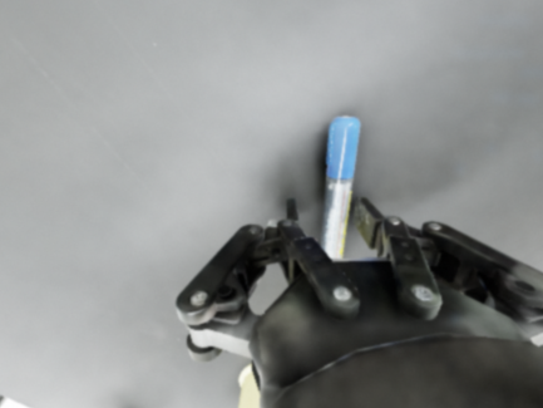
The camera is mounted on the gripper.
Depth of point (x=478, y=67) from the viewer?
~12.8 cm
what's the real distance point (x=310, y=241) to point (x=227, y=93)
~10.5 cm
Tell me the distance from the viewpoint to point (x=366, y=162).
~15.5 cm
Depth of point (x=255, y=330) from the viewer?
~7.0 cm
